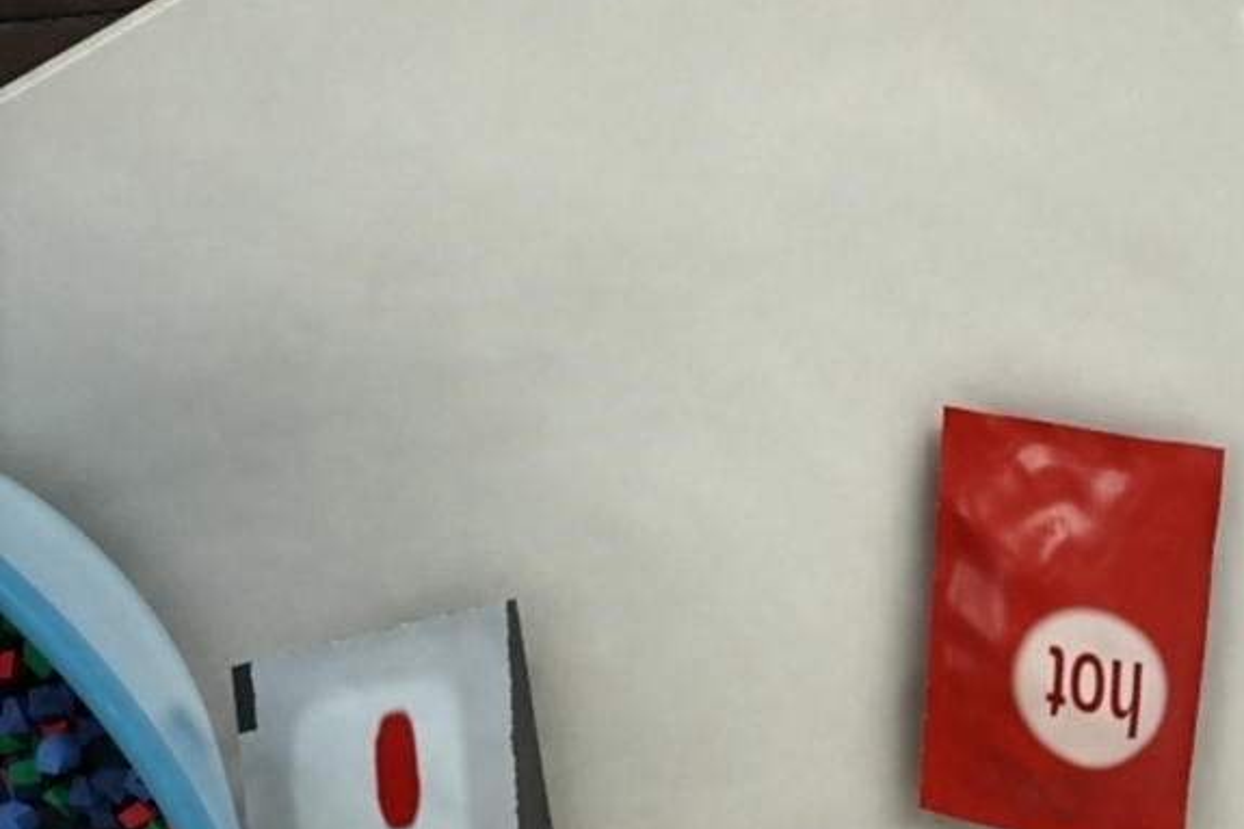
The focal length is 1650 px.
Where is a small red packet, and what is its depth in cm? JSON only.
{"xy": [1130, 522], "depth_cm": 22.1}
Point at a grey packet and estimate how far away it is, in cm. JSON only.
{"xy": [358, 827], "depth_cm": 23.9}
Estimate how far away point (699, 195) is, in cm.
21.6
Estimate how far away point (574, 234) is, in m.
0.22
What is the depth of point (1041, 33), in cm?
20.9
